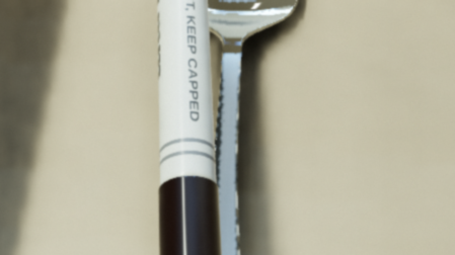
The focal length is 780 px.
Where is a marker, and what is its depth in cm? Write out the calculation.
Position in the image: (177, 138)
Edges: (159, 93), (211, 91)
Span in pixels = sqrt((211 - 159)^2 + (93 - 91)^2) = 52 px
Actual span ≈ 1.1 cm
Depth = focal length * actual span / span in pixels = 780 * 1.1 / 52 = 16.5 cm
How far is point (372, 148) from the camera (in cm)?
20.9
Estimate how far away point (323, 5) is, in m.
0.23
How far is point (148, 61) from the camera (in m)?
0.22
